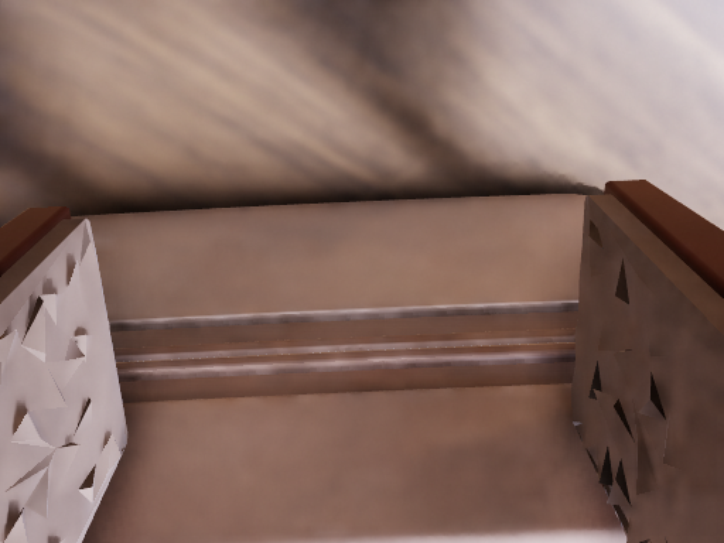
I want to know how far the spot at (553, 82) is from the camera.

93 mm

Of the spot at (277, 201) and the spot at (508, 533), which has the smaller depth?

the spot at (508, 533)

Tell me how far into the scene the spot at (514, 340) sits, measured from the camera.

83 mm

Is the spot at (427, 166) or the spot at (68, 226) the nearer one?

the spot at (68, 226)

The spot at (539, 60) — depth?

91 mm

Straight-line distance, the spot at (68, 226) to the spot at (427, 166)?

49 mm

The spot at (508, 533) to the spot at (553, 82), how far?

52 mm

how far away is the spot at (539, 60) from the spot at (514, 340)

32 mm

